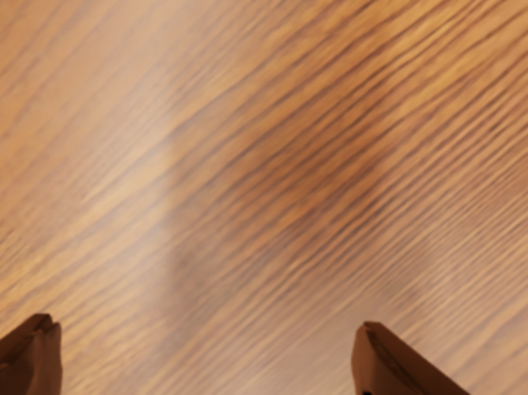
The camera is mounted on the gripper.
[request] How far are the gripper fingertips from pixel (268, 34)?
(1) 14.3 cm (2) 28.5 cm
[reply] (1)
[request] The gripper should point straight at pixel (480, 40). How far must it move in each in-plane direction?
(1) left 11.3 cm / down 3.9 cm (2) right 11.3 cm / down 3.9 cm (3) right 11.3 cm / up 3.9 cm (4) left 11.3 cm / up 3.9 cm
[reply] (3)
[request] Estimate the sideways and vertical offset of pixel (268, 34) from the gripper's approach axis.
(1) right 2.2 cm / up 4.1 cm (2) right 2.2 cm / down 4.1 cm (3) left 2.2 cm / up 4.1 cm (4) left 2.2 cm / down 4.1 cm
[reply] (1)
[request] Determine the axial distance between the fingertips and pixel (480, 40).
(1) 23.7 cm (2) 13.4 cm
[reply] (2)
